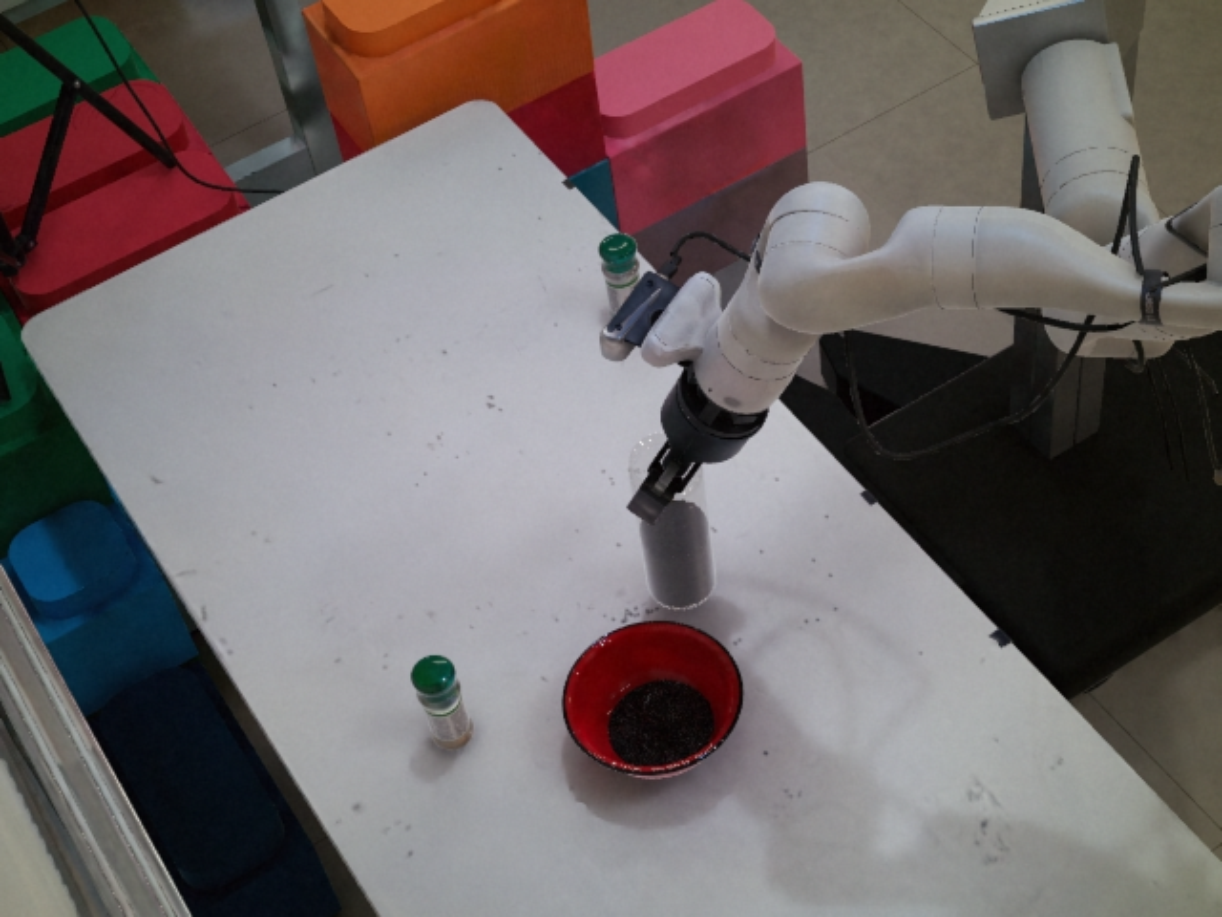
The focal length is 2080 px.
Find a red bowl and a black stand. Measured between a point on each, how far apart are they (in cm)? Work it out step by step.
Red bowl: pixel (676, 652), depth ≈ 185.7 cm
Black stand: pixel (12, 256), depth ≈ 237.9 cm
Gap in the image plane ≈ 84.4 cm
Depth gap = 237.9 - 185.7 = 52.2 cm
Straight-line distance = sqrt(gap in the image plane^2 + depth gap^2) = sqrt(84.4^2 + 52.2^2) = 99.2 cm
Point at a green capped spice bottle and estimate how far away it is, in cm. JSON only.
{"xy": [447, 725], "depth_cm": 182.7}
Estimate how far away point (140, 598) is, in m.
2.326
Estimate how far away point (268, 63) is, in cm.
336.5
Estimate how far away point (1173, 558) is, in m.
2.410
